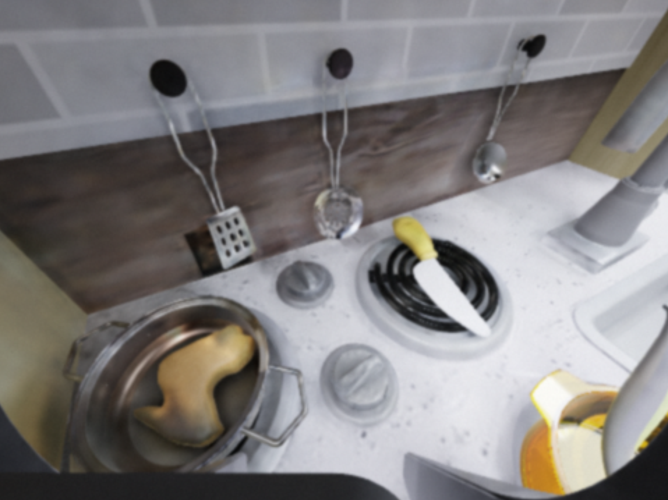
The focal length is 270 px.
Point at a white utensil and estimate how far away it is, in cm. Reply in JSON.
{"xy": [437, 291], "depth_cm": 21.5}
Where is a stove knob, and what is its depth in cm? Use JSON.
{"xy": [356, 386], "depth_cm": 16.9}
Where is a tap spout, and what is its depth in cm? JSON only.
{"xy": [629, 133], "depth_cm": 17.9}
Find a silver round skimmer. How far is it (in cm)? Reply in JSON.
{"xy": [342, 233], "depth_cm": 26.3}
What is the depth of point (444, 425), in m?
0.165
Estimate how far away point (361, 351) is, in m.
0.188
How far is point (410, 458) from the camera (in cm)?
10.1
